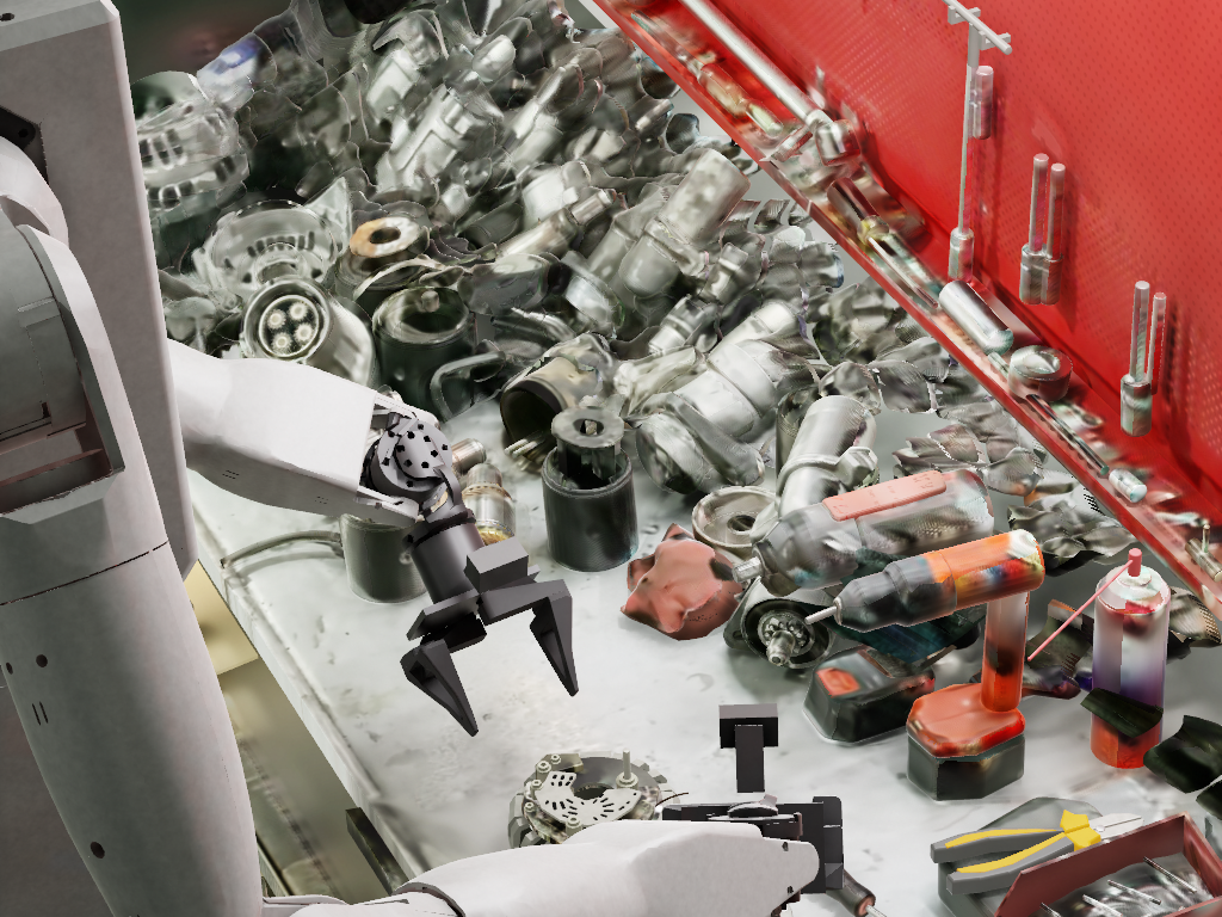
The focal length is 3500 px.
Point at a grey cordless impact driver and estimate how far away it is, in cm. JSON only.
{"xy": [816, 547], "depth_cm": 271.4}
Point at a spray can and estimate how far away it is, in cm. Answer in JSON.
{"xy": [1128, 595], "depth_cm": 270.6}
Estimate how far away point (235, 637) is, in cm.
348.7
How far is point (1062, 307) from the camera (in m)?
3.014
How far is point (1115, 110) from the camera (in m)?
2.826
